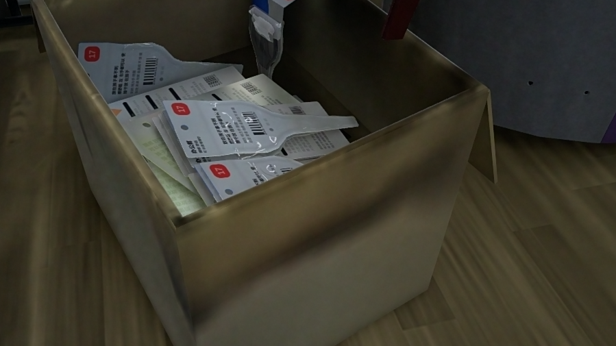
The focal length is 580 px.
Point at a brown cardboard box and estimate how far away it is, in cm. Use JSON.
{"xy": [335, 269], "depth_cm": 52.4}
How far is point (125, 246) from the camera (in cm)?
69.1
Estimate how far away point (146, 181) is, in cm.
40.2
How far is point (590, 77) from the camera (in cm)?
73.5
